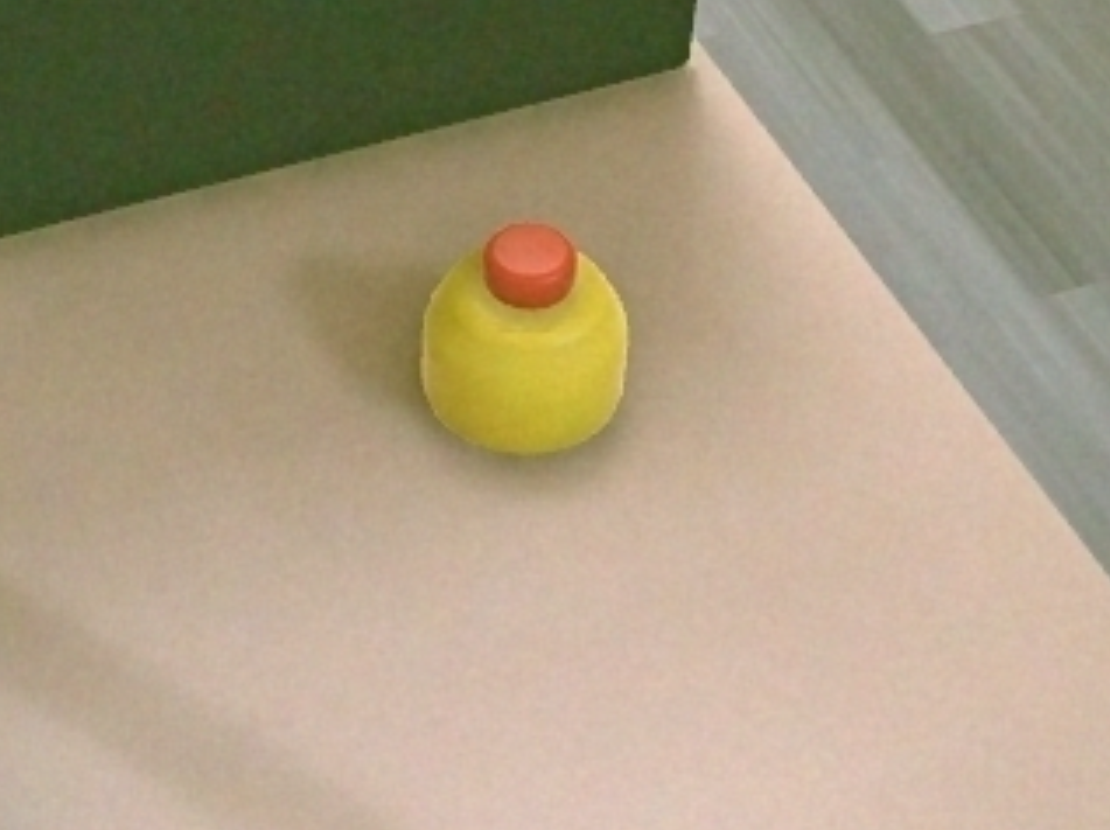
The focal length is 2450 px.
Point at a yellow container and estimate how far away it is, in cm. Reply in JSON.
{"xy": [526, 334], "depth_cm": 71.2}
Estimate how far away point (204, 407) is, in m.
0.75
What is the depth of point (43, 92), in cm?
75.2
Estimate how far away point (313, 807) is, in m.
0.65
